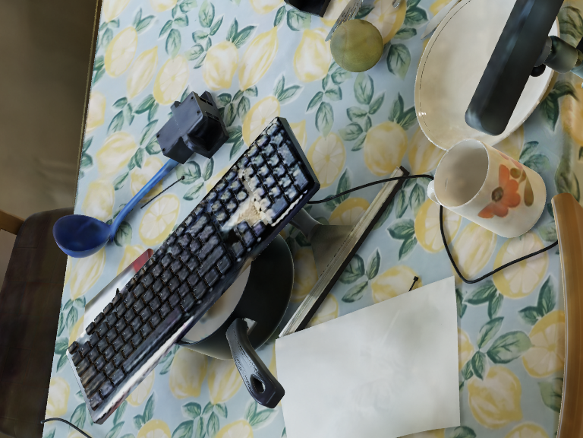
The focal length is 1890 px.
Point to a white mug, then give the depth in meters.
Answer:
[473, 183], 2.141 meters

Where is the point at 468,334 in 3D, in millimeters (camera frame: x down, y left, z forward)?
(129, -199, 2128)

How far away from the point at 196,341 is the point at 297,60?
426 mm

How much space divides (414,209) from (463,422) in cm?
29.4

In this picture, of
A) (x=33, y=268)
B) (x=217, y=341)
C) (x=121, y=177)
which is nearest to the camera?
(x=217, y=341)

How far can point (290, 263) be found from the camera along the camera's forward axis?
2367mm

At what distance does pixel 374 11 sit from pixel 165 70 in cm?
41.6

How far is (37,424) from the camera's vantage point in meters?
3.200

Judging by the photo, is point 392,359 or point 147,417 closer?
point 392,359

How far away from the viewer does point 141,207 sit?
2655 mm

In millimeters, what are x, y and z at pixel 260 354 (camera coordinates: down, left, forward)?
(170, 39, 2371)

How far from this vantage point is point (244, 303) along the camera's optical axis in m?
2.308

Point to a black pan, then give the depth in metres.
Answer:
(275,259), 2.347 metres

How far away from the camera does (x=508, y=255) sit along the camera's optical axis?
6.971ft

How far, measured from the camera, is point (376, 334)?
222.7 cm

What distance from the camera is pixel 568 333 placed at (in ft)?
5.784

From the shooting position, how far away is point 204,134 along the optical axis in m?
2.587

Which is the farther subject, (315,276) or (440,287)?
(315,276)

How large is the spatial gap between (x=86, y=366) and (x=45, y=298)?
854 mm

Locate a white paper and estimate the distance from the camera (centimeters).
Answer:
(360,378), 222.3 centimeters

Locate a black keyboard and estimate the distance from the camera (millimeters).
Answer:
(159,314), 2384 millimeters

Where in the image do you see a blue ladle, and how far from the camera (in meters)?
(77, 235), 2.707 meters
